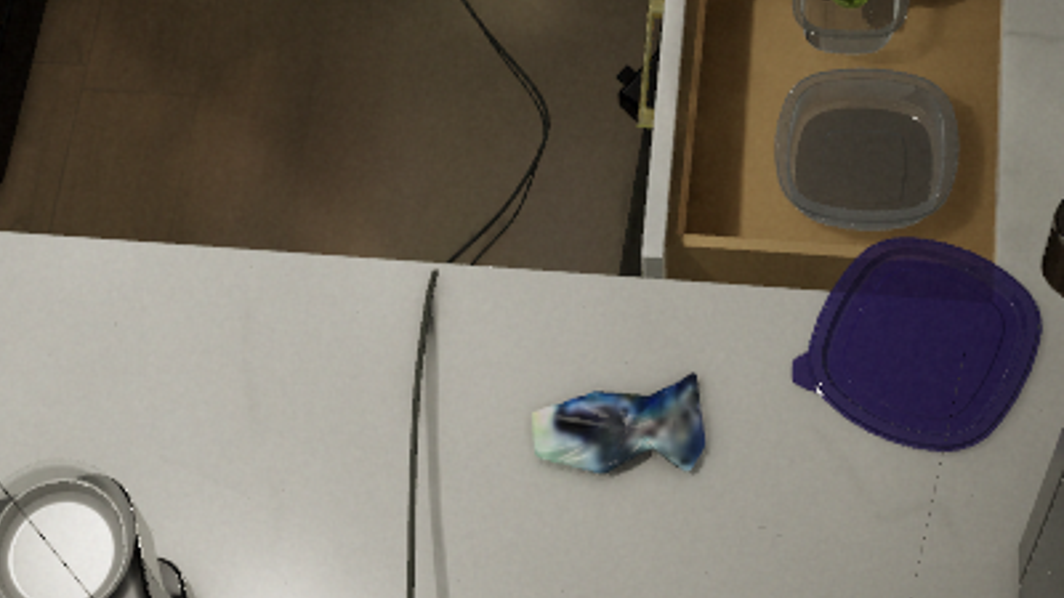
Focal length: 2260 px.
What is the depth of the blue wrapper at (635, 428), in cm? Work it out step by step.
Actual size ~ 14.3 cm
Edges: (535, 443), (701, 419)
Size in pixels = sqrt((701 - 535)**2 + (443 - 419)**2) = 168 px
Depth = focal length * actual size / size in pixels = 2260 * 14.3 / 168 = 192.4 cm
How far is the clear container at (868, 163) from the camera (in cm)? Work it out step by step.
Actual size ~ 17.4 cm
Edges: (774, 150), (960, 150)
Size in pixels = 960 - 774 = 186 px
Depth = focal length * actual size / size in pixels = 2260 * 17.4 / 186 = 211.4 cm
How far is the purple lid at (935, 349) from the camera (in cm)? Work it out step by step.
Actual size ~ 17.6 cm
Edges: (830, 293), (1018, 394)
Size in pixels = sqrt((1018 - 830)**2 + (394 - 293)**2) = 213 px
Depth = focal length * actual size / size in pixels = 2260 * 17.6 / 213 = 186.7 cm
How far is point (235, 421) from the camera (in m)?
2.039
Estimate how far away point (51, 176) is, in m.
3.305
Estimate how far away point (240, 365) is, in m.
2.064
